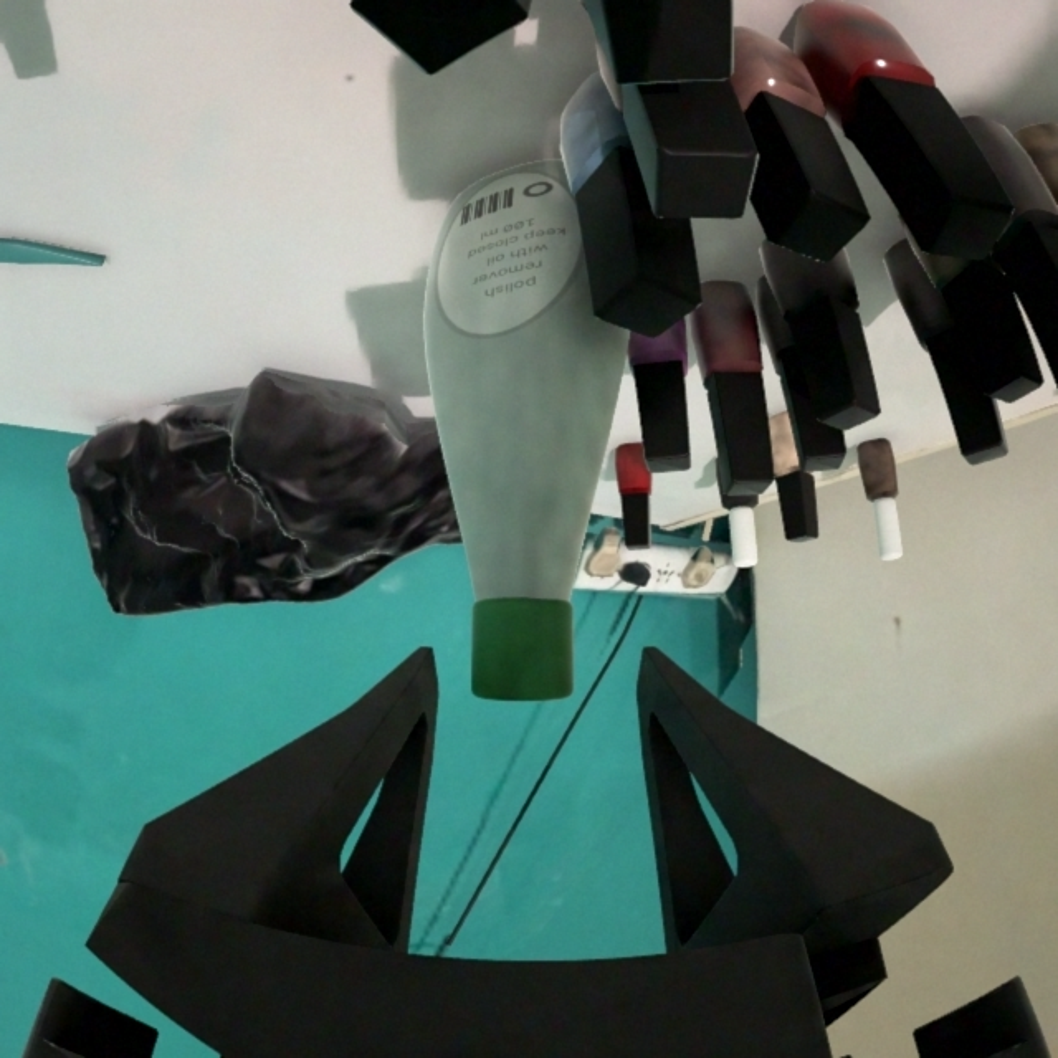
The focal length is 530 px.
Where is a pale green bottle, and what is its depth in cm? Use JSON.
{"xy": [503, 349], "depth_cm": 11.9}
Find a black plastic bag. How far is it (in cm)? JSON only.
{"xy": [157, 531], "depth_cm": 27.2}
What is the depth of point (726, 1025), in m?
0.03
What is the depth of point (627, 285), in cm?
9.0
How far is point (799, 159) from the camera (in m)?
0.07
